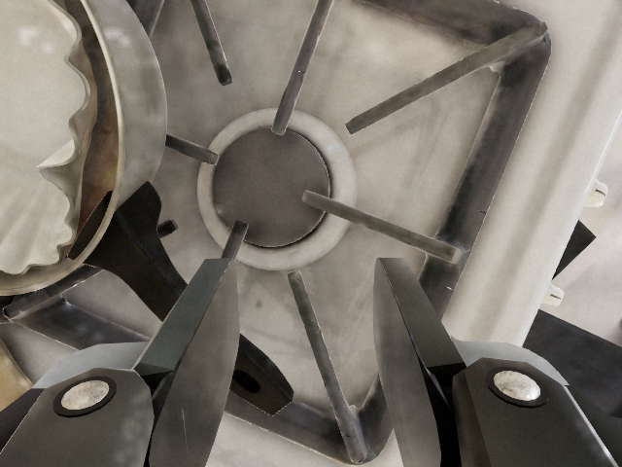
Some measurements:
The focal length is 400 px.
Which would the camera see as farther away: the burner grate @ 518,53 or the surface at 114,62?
the burner grate @ 518,53

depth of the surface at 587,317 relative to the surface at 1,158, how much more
91 cm

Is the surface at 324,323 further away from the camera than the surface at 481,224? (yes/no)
yes

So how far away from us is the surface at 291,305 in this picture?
26 cm

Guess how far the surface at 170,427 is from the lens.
5 cm

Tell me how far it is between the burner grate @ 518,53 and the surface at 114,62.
19 cm

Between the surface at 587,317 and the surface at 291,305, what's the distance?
118 cm

